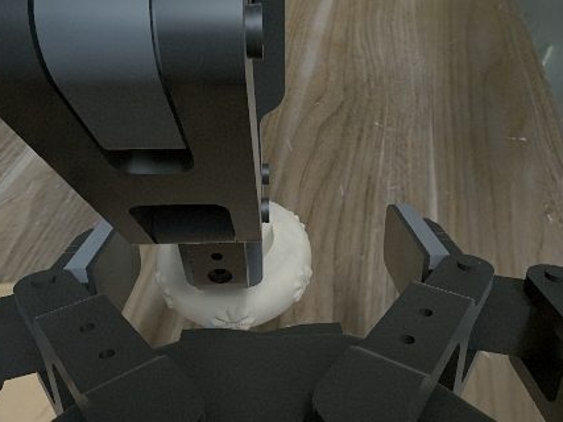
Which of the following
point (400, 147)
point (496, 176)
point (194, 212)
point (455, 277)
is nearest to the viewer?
point (194, 212)

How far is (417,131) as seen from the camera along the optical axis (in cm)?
36.1

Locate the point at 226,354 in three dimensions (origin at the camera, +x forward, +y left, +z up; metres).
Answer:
(0.083, 0.010, -0.025)

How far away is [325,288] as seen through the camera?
0.850ft

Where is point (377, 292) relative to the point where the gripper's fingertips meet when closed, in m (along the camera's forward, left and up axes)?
(0.102, -0.060, -0.039)

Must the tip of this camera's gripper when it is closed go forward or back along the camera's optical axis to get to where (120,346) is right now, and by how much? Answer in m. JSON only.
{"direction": "back", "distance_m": 0.079}

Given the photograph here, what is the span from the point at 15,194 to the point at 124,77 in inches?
12.32

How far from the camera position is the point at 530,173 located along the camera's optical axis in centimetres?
32.7

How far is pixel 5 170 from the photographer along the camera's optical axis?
32.6 centimetres

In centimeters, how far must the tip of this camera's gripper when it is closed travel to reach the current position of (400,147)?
22.1

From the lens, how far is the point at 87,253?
119 mm

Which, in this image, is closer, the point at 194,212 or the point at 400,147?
the point at 194,212

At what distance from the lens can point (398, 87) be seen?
405 millimetres

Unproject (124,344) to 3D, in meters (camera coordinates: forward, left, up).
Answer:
(0.077, 0.025, -0.022)

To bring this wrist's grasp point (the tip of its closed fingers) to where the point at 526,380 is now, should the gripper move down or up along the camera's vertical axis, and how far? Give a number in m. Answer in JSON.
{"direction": "down", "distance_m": 0.032}

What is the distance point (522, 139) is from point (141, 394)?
0.366m

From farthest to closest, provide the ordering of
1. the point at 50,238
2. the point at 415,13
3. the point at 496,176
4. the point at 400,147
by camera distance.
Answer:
the point at 415,13 > the point at 400,147 > the point at 496,176 > the point at 50,238

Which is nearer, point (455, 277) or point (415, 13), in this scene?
point (455, 277)

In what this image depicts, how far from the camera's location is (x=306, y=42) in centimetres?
46.1

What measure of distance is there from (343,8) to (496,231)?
1.110ft

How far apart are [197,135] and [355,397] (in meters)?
0.040

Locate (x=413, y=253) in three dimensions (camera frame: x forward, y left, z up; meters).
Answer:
(0.123, -0.035, -0.011)

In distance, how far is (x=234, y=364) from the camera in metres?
0.081

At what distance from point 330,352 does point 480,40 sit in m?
0.478

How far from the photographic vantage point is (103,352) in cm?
7.6

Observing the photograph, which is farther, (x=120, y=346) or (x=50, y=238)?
(x=50, y=238)

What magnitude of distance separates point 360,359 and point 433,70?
409 mm
